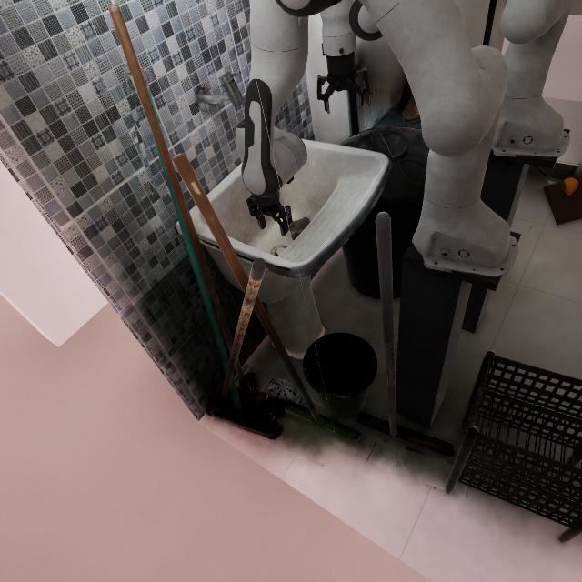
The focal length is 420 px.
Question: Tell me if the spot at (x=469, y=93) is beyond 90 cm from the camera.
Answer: no

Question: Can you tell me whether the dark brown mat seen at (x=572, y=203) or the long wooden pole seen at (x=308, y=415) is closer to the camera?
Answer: the long wooden pole

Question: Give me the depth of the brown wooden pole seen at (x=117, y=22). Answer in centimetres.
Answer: about 82 cm

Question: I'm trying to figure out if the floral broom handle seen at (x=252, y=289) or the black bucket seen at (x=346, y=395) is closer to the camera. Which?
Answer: the floral broom handle

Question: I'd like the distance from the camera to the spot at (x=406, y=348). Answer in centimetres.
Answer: about 124 cm

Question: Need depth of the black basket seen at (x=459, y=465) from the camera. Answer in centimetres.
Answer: about 116 cm

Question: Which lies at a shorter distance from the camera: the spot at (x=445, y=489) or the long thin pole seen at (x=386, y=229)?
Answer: the long thin pole seen at (x=386, y=229)

